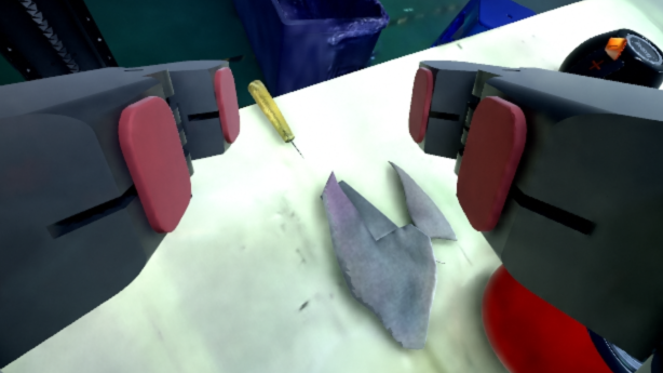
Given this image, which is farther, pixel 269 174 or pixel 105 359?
pixel 269 174

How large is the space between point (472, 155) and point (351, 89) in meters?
0.31

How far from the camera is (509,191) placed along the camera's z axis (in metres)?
0.07

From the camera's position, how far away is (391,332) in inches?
9.47

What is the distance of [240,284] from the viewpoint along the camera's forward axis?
0.778 ft

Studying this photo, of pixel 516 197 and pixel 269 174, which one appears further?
pixel 269 174

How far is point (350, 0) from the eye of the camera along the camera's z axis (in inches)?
55.67

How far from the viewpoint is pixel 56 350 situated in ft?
0.63

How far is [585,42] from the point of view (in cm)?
44.9

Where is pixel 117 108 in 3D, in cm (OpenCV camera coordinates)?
(-4.6, -1.7, 6.0)

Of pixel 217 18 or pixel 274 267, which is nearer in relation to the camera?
pixel 274 267

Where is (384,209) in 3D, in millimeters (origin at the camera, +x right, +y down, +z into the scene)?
(59, 25, 304)

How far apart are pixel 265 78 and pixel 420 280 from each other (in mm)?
1453

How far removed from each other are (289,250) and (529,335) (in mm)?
203

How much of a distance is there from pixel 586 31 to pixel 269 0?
1.02 metres

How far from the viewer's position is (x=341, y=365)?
231 mm

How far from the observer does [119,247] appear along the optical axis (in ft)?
0.20

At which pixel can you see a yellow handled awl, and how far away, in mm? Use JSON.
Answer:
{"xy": [287, 136], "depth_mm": 298}
